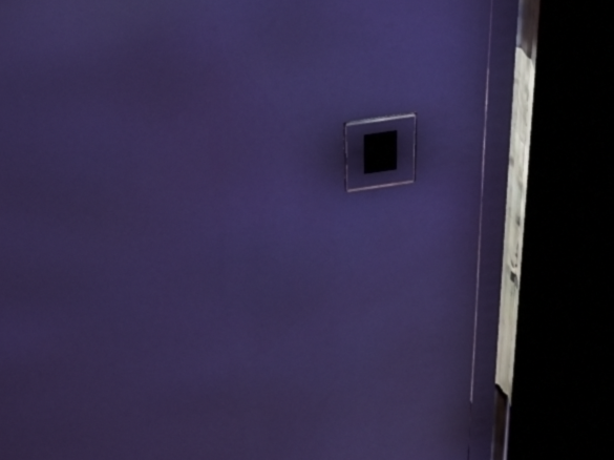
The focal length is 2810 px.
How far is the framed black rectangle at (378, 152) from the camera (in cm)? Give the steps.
Actual span ~ 3.7 cm
Edges: (364, 152), (396, 152)
Span in pixels = 396 - 364 = 32 px
Depth = focal length * actual span / span in pixels = 2810 * 3.7 / 32 = 324.9 cm
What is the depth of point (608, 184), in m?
3.10
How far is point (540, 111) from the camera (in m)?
2.97
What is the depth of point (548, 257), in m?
3.19
